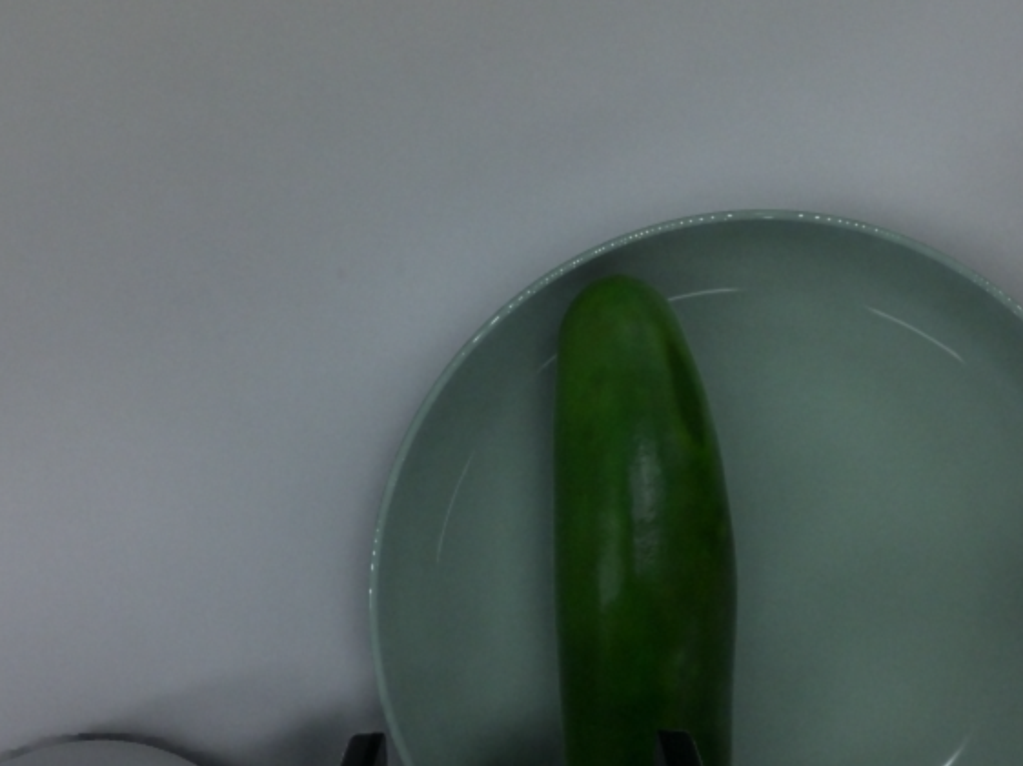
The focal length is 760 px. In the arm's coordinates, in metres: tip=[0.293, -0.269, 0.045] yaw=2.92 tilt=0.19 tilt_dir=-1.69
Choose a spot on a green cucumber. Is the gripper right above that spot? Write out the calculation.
Green cucumber: pixel (665, 597)
Going straight down, the gripper lands at: (527, 655)
Offset right in the image ≈ 0.032 m
Offset up in the image ≈ 0.029 m
Image right, in the arm's axes = (cos(yaw), sin(yaw)) = (cos(2.92), sin(2.92)) = (-0.976, 0.220)
Image up, in the arm's axes = (-sin(yaw), cos(yaw)) = (-0.220, -0.976)
Move = offset right × image right + offset up × image up = 0.032 × (-0.976, 0.220) + 0.029 × (-0.220, -0.976) = (-0.038, -0.021) m
New position = tip + move = (0.293, -0.269) + (-0.038, -0.021) = (0.255, -0.290) m
Distance to move = √((-0.038)² + (-0.021)²) = 0.043 m
Lined up (within 0.02 m)? 0.043 ≥ 0.02, so no
